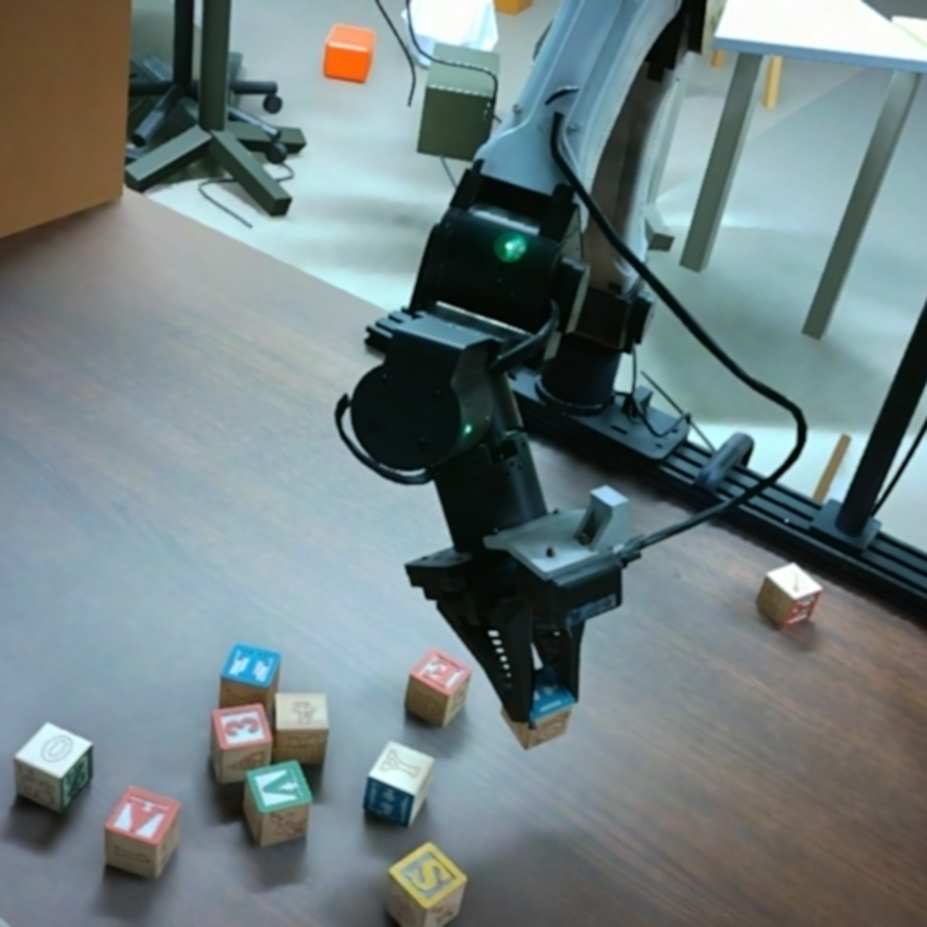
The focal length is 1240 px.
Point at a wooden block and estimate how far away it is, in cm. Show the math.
Location: (310, 726)
Edges: (272, 728), (328, 728)
Apparent size = 328 - 272 = 56 px
Real size ≈ 3.3 cm
Depth = focal length × real size / apparent size = 1240 × 3.3 / 56 = 73.1 cm
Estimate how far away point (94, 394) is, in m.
1.010
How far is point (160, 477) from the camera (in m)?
0.936
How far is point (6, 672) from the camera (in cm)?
75.7
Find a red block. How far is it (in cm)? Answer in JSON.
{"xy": [239, 730], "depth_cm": 71.0}
